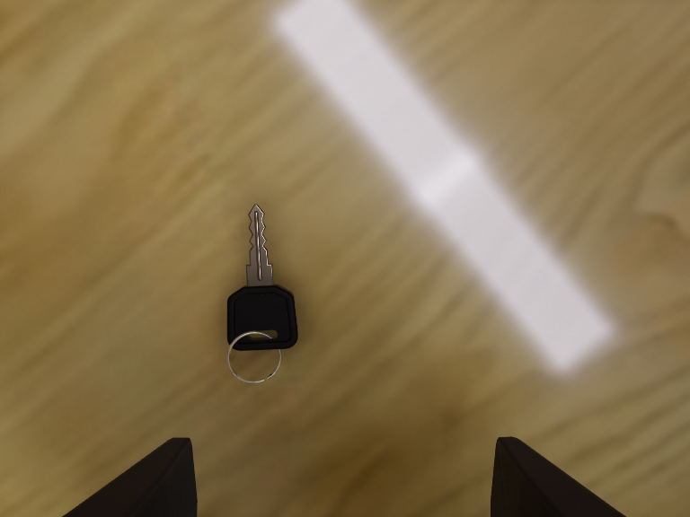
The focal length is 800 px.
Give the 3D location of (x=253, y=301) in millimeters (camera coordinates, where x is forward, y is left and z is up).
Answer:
(241, 27, -13)

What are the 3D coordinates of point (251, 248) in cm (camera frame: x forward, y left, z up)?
(24.1, 2.8, 0.3)

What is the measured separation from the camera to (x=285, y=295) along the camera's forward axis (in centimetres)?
24.0

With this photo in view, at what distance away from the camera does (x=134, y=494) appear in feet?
0.30

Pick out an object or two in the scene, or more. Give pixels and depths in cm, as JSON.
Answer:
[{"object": "black key", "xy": [251, 311], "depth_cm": 24.2}]

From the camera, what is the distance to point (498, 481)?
11.6 centimetres

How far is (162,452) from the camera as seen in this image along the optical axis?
10.8 cm

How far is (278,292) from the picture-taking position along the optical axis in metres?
0.24

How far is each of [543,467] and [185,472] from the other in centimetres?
4.9

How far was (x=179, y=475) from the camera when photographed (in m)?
0.11

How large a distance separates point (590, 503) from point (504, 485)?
23 mm

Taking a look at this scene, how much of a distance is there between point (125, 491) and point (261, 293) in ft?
0.49

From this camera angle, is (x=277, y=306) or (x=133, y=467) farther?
(x=277, y=306)

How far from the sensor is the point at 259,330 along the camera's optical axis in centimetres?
24.4

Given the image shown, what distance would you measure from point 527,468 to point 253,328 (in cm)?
15.0

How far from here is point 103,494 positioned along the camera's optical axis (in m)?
0.09

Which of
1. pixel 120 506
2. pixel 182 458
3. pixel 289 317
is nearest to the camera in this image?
pixel 120 506

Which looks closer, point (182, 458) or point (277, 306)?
point (182, 458)
